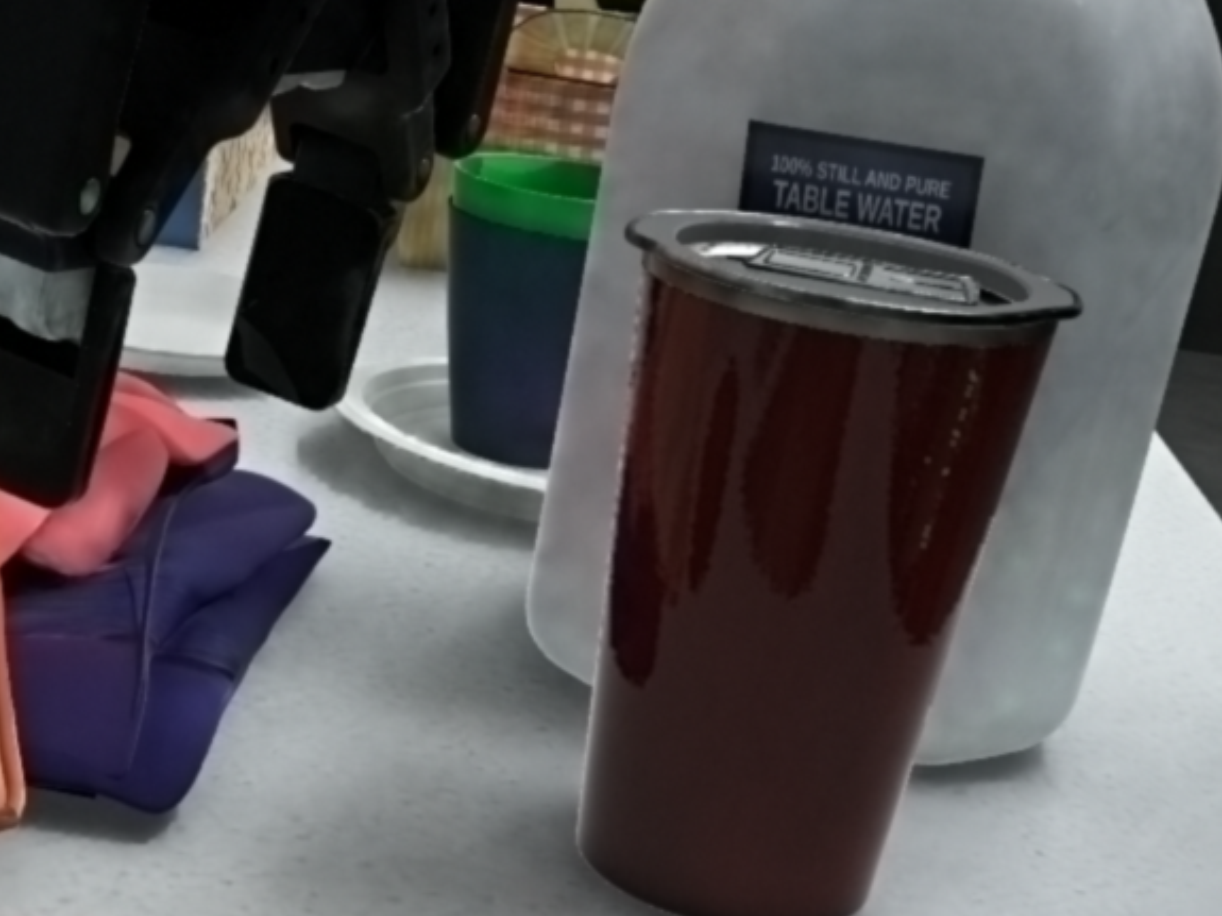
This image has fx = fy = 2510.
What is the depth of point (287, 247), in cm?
43.9
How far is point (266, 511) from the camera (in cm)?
73.7
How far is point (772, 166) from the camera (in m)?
0.598
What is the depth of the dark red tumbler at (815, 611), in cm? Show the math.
Real size ≈ 7.5 cm
Endpoints: (606, 576), (954, 635)
Apparent size = √((954 - 606)² + (635 - 576)²) = 353 px
Distance = focal length · real size / apparent size = 2510 · 7.5 / 353 = 53.3 cm
